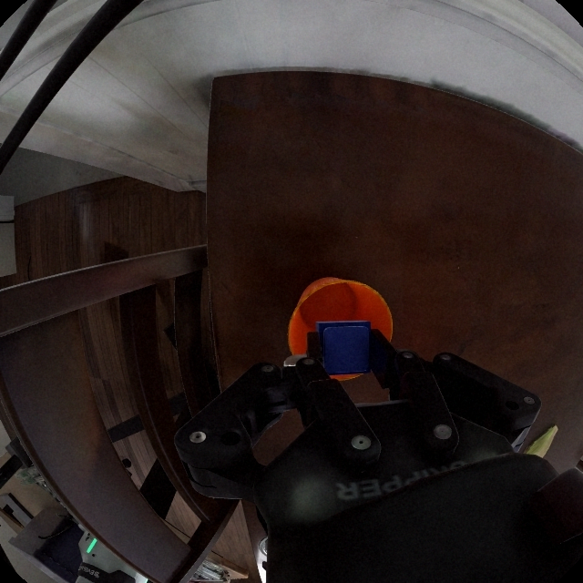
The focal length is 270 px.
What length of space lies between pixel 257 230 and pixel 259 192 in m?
0.037

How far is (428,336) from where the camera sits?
0.276m

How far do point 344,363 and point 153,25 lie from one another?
0.992ft

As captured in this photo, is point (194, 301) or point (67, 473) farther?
point (194, 301)

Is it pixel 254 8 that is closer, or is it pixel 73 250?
pixel 254 8

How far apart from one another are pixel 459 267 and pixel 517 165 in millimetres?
168

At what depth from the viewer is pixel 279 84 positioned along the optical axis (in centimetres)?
22.2

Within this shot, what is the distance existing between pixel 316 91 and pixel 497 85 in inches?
8.32

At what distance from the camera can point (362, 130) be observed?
0.763ft

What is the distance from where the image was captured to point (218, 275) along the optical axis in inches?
10.41

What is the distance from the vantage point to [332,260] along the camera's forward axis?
260 mm

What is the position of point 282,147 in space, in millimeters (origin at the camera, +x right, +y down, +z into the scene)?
(-8, -140, 238)

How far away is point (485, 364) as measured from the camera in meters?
0.285

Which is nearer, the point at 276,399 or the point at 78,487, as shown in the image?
the point at 276,399

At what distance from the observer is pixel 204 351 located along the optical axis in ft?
3.617

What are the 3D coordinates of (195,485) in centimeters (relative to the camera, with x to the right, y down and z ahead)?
(-3.3, 6.6, 7.2)

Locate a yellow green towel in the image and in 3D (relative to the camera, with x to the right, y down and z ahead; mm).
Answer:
(544,442), at (525, 313, 323)

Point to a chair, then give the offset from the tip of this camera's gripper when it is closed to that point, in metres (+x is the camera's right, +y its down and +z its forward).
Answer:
(39, 376), offset (-0.213, 0.029, -0.038)

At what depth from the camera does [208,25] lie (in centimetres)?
14.3
